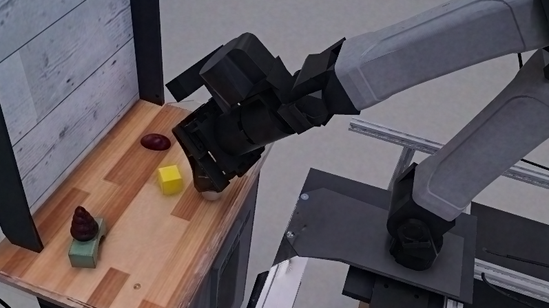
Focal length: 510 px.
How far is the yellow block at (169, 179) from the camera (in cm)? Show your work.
Physical size ~ 3.9 cm
Edges: (167, 166), (173, 193)
Size in pixels = sqrt((173 - 167)**2 + (193 - 166)**2) = 28 px
Depth = focal length * physical size / size in pixels = 510 * 3.9 / 28 = 71.0 cm
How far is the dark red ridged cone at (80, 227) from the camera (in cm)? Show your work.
Physical size ~ 3.4 cm
Edges: (72, 236), (92, 216)
Size in pixels = sqrt((92 - 72)**2 + (236 - 216)**2) = 28 px
Depth = focal length * physical size / size in pixels = 510 * 3.4 / 28 = 61.9 cm
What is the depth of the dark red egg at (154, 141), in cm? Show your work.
Physical size ~ 4.8 cm
Edges: (140, 141), (170, 141)
Size in pixels = 170 - 140 = 30 px
Depth = focal length * physical size / size in pixels = 510 * 4.8 / 30 = 81.6 cm
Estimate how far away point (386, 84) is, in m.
0.49
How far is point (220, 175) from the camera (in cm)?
65.1
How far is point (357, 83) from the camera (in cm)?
49.0
